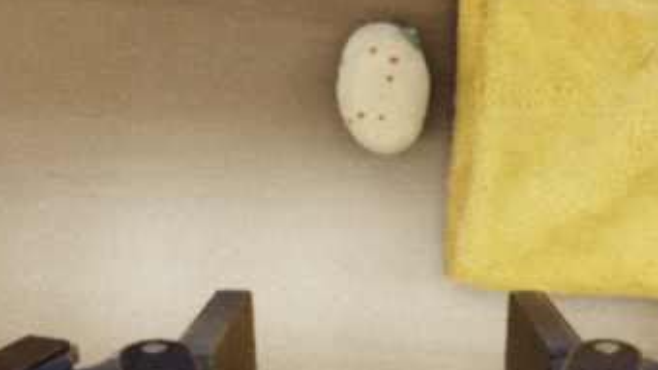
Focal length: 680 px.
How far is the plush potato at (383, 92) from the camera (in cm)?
30.9
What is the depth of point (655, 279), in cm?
32.0
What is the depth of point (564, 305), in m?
0.345
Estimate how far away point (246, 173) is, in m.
0.340
